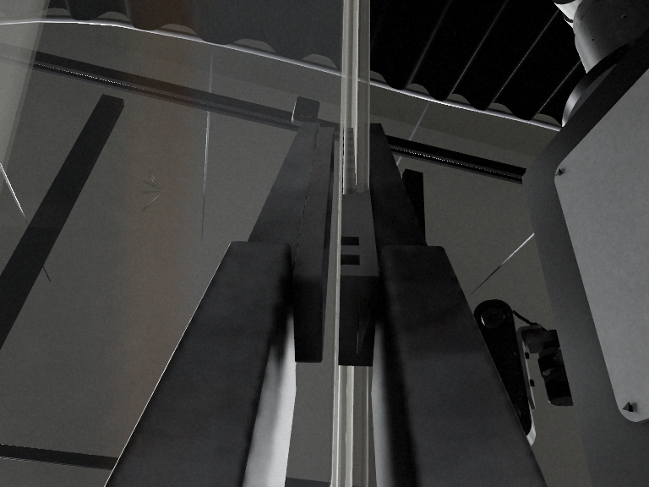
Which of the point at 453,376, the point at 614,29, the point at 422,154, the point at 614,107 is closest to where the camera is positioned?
the point at 453,376

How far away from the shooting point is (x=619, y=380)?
0.31 m

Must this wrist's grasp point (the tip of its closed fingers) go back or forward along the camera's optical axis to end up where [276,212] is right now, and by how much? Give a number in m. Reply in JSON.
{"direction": "back", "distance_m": 0.038}

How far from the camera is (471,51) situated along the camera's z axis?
5.622 ft

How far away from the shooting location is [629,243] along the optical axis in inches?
12.57

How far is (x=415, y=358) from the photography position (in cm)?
3.2

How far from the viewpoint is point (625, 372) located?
30.2 centimetres

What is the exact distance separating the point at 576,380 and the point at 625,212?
0.12 metres

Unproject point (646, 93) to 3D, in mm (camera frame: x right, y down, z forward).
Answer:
(222, -103, 329)

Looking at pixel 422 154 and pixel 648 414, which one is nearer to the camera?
pixel 648 414

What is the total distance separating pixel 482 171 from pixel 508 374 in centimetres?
120.1

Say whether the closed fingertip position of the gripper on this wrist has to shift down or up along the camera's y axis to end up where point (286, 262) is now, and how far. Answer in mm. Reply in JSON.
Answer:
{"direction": "down", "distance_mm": 20}

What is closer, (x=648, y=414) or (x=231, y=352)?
(x=231, y=352)

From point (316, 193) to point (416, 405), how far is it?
41 millimetres

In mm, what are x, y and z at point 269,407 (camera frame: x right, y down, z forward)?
(-4, 12, 34)

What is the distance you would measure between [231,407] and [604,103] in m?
0.43

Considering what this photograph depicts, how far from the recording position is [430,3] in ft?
5.18

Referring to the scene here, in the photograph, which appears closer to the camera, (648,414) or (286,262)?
(286,262)

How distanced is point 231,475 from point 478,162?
164.1 centimetres

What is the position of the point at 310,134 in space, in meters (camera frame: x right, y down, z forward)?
(-0.003, -0.020, 0.088)

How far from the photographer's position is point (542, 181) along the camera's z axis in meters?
0.44

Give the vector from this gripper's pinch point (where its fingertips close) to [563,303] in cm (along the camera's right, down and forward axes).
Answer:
(18.6, 6.5, 28.1)

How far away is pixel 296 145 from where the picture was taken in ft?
0.27

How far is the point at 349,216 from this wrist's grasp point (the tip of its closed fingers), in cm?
4.1

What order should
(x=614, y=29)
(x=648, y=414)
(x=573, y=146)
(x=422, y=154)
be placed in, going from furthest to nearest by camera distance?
(x=422, y=154) → (x=614, y=29) → (x=573, y=146) → (x=648, y=414)

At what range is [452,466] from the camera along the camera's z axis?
2.5 centimetres

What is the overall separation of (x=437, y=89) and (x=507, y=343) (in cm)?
154.9
